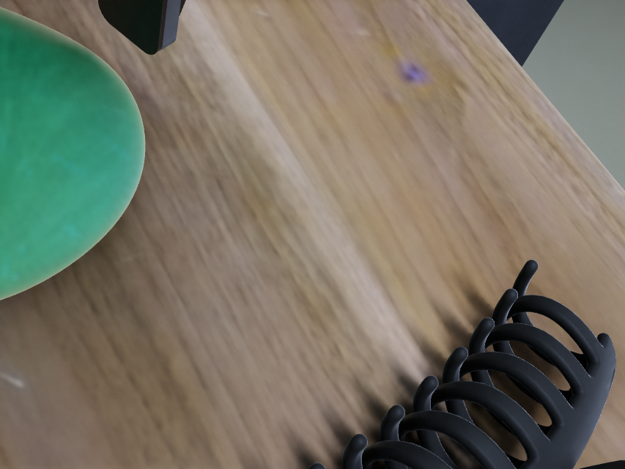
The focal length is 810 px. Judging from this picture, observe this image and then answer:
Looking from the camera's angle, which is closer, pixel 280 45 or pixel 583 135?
pixel 280 45

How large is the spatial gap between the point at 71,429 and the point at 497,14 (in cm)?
60.2

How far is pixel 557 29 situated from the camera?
179.7 cm

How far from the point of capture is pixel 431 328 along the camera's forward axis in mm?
237

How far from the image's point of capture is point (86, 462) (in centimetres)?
19.2

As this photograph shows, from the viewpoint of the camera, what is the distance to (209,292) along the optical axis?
0.226m

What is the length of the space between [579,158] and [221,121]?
0.421 ft

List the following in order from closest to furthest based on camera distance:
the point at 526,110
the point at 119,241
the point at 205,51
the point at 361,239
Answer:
the point at 119,241 → the point at 361,239 → the point at 205,51 → the point at 526,110

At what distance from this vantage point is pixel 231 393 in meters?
0.211

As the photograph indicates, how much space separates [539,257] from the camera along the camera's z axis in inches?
10.31

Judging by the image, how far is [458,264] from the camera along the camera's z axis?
25.2 centimetres

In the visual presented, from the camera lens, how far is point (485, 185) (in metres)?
0.274

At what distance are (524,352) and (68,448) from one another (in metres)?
0.130

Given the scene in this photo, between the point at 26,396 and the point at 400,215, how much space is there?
0.124m

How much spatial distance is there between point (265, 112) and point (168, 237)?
0.197ft

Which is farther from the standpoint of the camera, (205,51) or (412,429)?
(205,51)

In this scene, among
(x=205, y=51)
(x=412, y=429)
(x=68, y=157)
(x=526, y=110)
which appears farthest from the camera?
(x=526, y=110)

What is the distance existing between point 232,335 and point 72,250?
0.051 metres

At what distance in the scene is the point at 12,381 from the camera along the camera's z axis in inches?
7.81

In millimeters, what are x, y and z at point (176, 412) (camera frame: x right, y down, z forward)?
(-34, 45, 204)

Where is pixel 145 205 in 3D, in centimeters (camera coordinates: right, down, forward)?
(-4.9, -0.8, 23.6)

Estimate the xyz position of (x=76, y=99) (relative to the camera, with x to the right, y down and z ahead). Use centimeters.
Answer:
(-5.2, -3.0, 17.8)

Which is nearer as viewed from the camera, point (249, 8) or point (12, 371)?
point (12, 371)
